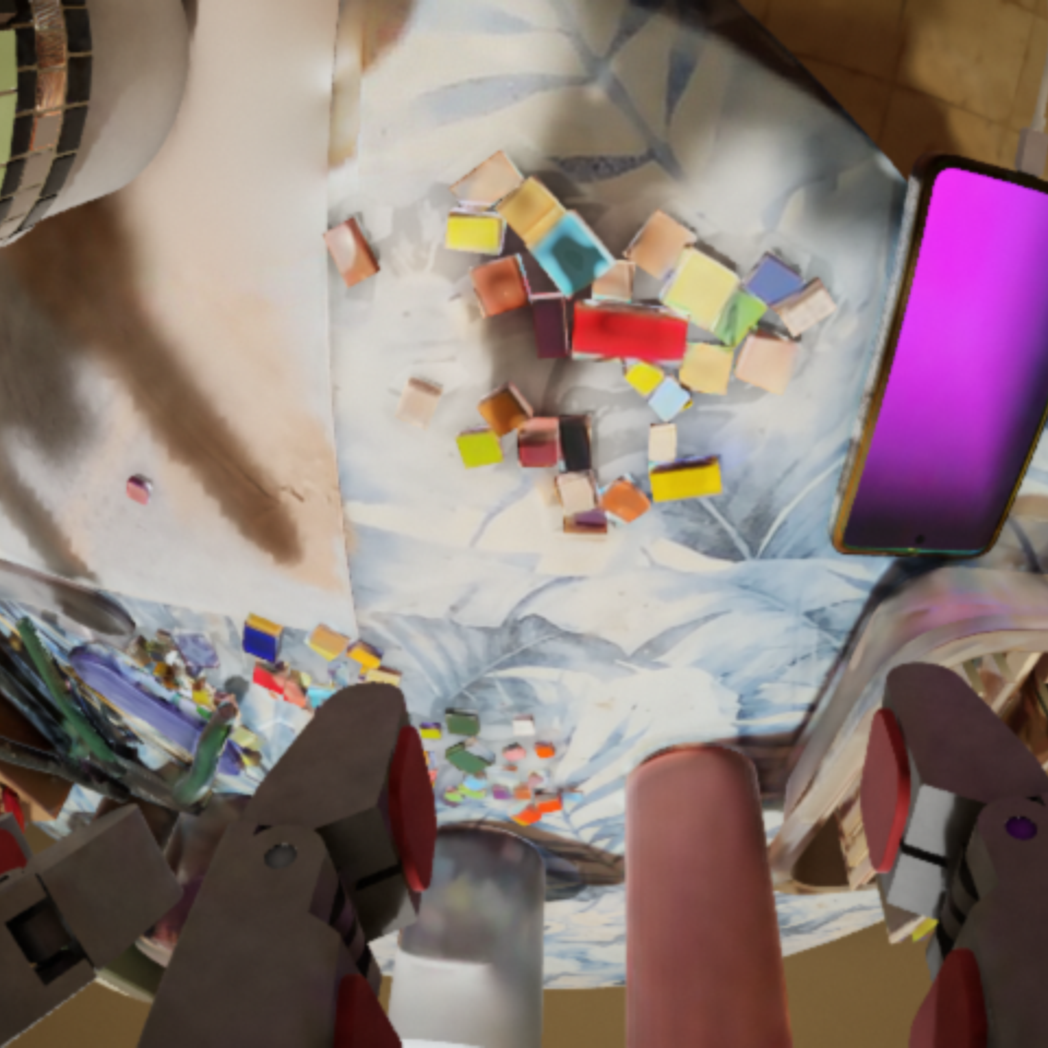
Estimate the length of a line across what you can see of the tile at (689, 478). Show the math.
Actual span ≈ 2.7 cm
Edges: (650, 482), (720, 475)
Span in the image = √((720 − 650)² + (482 − 475)²) = 70 px
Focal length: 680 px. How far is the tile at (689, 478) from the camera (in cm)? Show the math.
Depth = focal length × actual span ÷ span in the image = 680 × 2.7 ÷ 70 = 26.2 cm
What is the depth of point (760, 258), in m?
0.21
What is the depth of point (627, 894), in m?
0.31
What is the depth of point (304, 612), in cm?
30.5
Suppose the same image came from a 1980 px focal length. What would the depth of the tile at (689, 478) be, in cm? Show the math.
Depth = focal length × actual span ÷ span in the image = 1980 × 2.7 ÷ 70 = 76.4 cm
